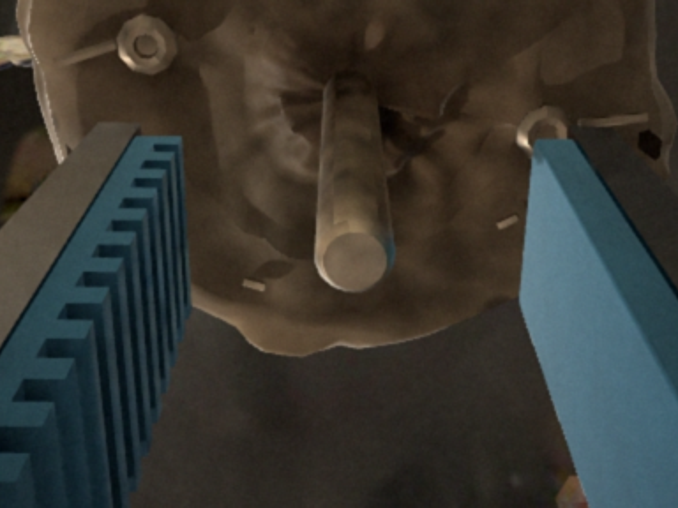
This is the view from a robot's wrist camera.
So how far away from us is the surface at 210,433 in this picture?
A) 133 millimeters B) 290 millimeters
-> B
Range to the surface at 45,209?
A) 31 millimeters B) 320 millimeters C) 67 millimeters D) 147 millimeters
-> C
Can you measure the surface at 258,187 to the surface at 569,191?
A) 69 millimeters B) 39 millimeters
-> A
